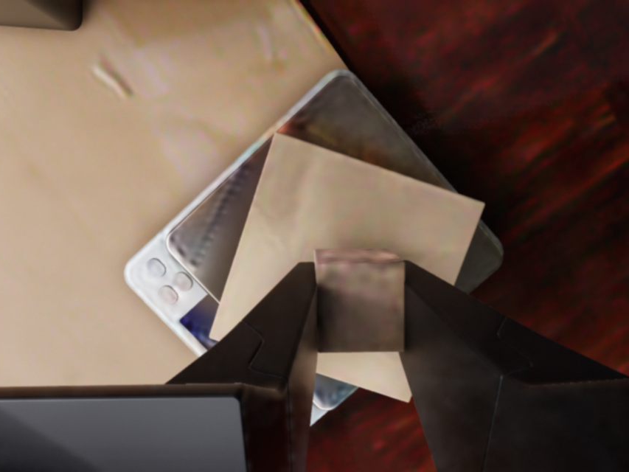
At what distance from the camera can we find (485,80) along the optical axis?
205mm

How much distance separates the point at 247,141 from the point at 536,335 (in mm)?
156

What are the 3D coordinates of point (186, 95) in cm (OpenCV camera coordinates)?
(-5.5, -6.0, 19.8)

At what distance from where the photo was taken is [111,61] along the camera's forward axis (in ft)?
0.640

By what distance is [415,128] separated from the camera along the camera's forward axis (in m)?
0.207

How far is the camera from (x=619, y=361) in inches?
8.76

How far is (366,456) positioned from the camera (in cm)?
22.5

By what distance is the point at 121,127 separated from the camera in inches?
7.82

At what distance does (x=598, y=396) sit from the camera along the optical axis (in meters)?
0.043

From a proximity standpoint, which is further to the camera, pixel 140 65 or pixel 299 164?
pixel 140 65

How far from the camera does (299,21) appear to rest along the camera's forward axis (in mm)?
195

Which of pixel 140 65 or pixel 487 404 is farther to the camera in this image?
pixel 140 65

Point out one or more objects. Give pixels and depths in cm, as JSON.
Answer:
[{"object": "tiny wooden block", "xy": [368, 278], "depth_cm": 9.4}]

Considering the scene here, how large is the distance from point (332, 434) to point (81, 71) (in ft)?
0.656

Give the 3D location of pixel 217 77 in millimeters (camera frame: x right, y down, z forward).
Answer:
(-42, -68, 197)

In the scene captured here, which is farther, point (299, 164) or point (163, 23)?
point (163, 23)

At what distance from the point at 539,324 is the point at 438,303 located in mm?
163

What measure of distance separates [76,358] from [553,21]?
10.23 inches
